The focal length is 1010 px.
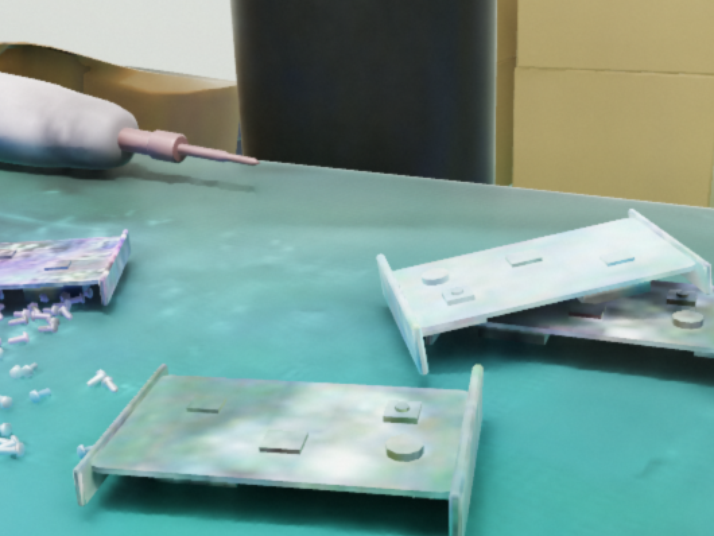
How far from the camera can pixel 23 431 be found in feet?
0.638

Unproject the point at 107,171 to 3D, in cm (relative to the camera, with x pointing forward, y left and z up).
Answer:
(38.4, 9.5, 3.7)

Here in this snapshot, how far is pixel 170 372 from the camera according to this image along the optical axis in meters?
0.217

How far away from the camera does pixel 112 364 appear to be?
0.222m

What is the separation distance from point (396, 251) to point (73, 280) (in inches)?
3.53

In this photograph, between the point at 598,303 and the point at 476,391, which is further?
the point at 598,303

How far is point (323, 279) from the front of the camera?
26.6 centimetres

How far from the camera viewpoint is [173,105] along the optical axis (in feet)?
2.559

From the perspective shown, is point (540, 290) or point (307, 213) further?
point (307, 213)

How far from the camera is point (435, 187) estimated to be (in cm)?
34.5

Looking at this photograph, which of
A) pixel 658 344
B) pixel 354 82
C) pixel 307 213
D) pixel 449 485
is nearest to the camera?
pixel 449 485

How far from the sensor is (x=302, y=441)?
0.168 meters

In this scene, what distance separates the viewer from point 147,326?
0.241 meters

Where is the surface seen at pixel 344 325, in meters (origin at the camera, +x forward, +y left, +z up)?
(0.237, 0.003, -0.013)

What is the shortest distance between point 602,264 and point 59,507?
12.2cm

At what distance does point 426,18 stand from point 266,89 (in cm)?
8.1

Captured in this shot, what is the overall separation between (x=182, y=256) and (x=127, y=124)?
103mm
